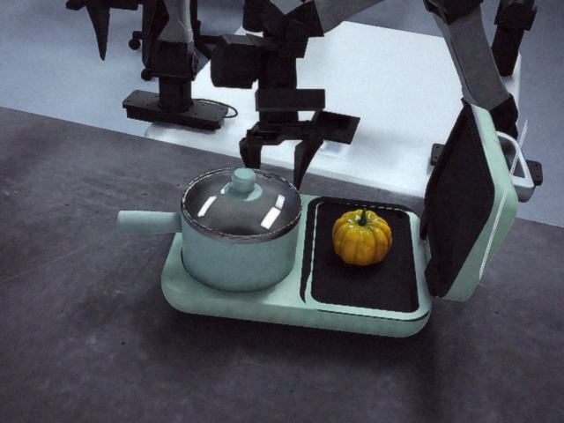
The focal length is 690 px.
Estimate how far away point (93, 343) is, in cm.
87.4
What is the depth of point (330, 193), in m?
1.19
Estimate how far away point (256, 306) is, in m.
0.88
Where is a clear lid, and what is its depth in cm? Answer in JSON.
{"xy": [255, 191], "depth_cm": 88.4}
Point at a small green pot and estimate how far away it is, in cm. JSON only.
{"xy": [228, 270], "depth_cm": 86.8}
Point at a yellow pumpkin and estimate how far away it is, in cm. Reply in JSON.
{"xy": [352, 235], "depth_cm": 93.4}
